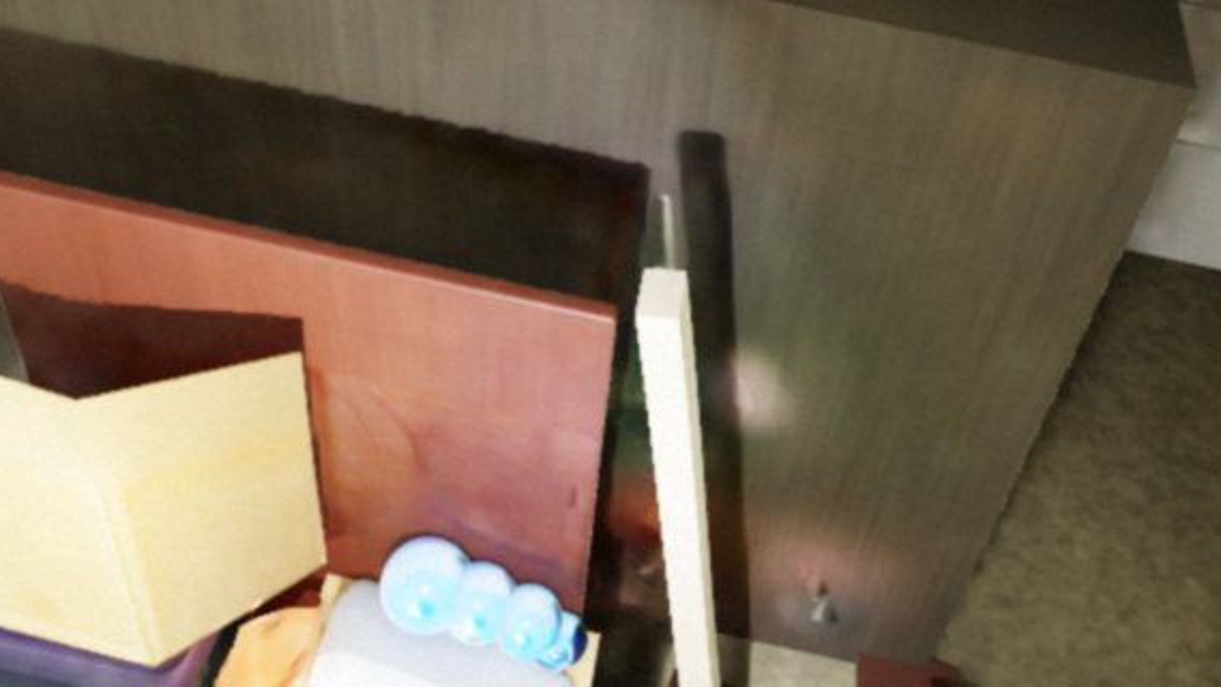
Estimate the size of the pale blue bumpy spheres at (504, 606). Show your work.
Physical size ≈ 36.5 cm
Endpoints: (382, 574), (585, 628)
Size in pixels = √((585 - 382)² + (628 - 574)²) = 210 px
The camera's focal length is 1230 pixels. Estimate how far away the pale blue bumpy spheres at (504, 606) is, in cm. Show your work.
Distance from the camera = focal length × physical size / size in pixels = 1230 × 36.5 / 210 = 213.8 cm
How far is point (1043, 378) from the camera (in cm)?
247.8
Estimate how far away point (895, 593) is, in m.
3.02
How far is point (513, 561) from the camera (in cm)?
213.5
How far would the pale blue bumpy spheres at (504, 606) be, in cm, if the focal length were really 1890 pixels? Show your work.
Distance from the camera = focal length × physical size / size in pixels = 1890 × 36.5 / 210 = 328.5 cm
